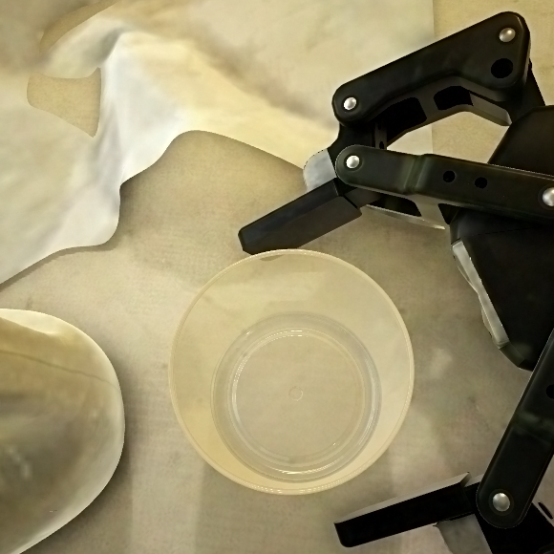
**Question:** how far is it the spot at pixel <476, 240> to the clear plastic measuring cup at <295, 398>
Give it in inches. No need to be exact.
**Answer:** 3 inches

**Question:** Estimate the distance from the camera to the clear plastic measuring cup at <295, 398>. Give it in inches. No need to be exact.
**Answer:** 8 inches

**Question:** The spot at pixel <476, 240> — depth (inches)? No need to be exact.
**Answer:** 6 inches

